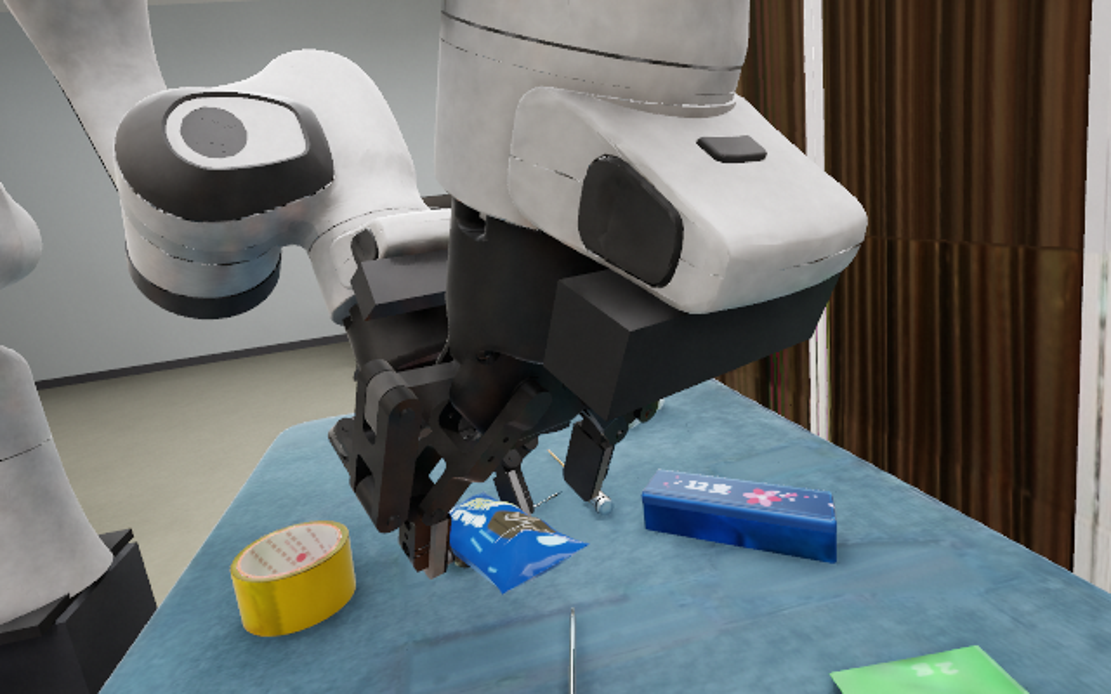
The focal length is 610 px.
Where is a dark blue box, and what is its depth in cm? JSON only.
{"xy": [797, 545], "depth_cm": 49.1}
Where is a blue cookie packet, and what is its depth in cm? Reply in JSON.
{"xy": [483, 547], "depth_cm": 35.2}
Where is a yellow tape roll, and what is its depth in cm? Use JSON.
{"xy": [315, 587], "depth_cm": 47.9}
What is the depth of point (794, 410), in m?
1.27
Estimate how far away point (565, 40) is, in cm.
14.0
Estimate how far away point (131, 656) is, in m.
0.47
